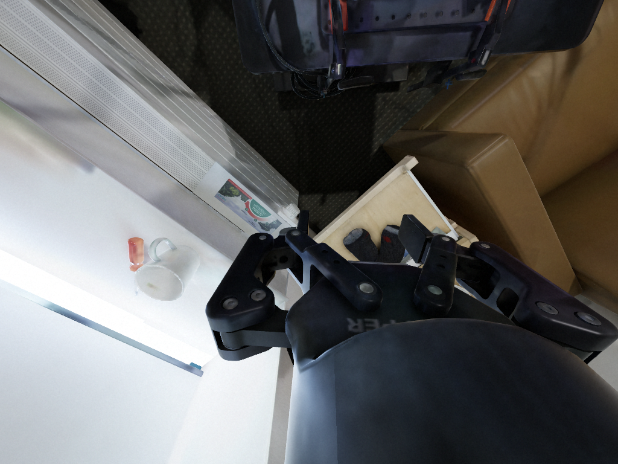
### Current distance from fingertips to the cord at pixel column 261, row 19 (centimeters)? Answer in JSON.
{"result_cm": 37.1}

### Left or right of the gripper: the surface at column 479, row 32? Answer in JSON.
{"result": "right"}

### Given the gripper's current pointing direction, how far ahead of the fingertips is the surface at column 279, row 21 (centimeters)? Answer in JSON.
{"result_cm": 29.6}

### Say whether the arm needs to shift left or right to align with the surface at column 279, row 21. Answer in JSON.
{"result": "left"}

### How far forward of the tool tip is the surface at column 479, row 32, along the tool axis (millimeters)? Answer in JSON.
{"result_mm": 316}

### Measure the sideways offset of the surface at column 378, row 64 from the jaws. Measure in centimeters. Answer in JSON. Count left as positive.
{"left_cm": -7.4}

